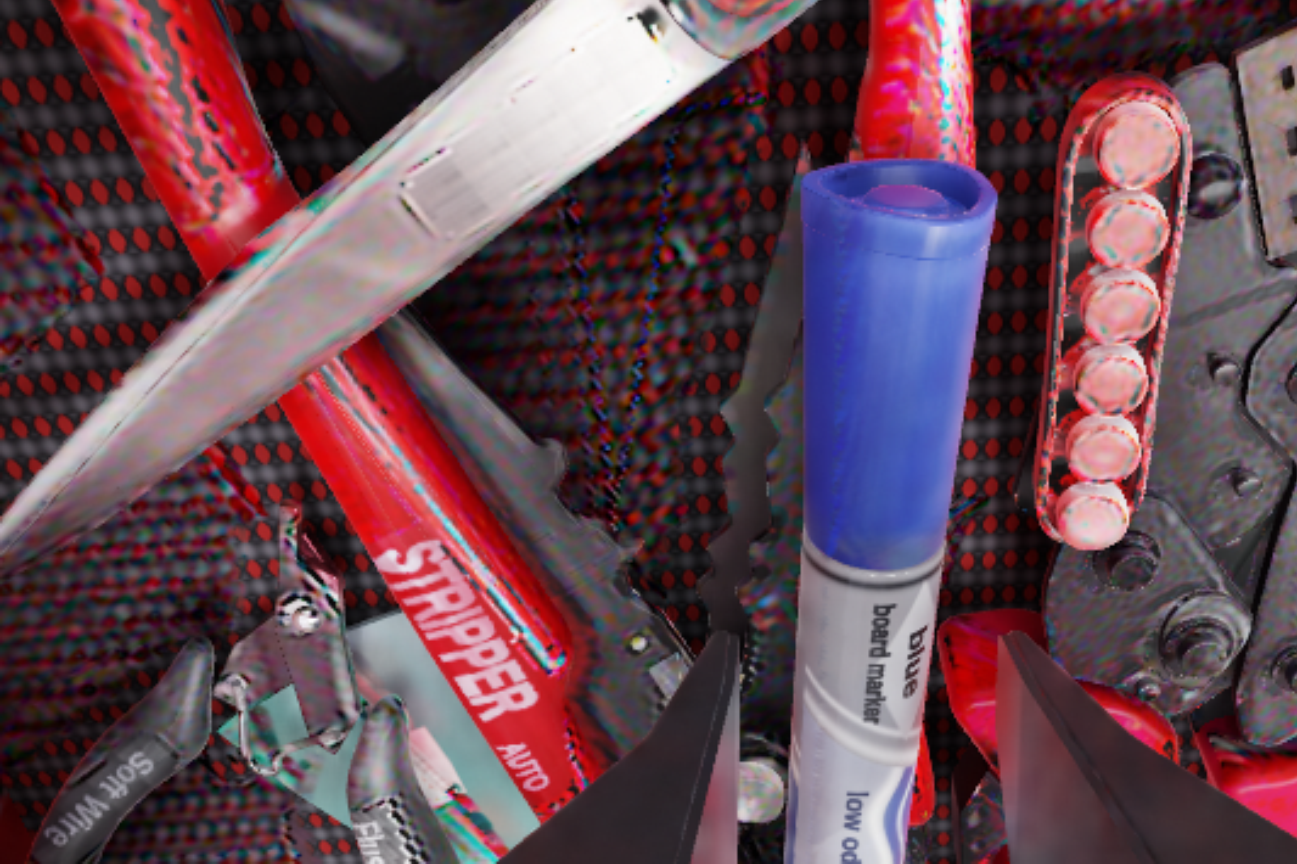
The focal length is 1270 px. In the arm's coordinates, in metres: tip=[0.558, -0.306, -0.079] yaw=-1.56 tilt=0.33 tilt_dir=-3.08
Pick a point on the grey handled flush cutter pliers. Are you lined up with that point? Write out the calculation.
Grey handled flush cutter pliers: at (96, 789)
Where the gripper would land: (860, 620)
Gap right in the picture ≈ -0.099 m
Gap up in the picture ≈ -0.030 m
Picture right, in the arm's axes = (cos(yaw), sin(yaw)) = (cos(-1.56), sin(-1.56)) = (0.011, -1.000)
Picture up, in the arm's axes = (-sin(yaw), cos(yaw)) = (1.000, 0.011)
Move = gap right × picture right + gap up × picture up = -0.099 × (0.011, -1.000) + (-0.030) × (1.000, 0.011) = (-0.031, 0.099) m
New position = tip + move = (0.558, -0.306) + (-0.031, 0.099) = (0.527, -0.207) m
Length of the move = √((-0.031)² + 0.099²) = 0.104 m
Lined up (within 0.02 m)? 0.104 ≥ 0.02, so no
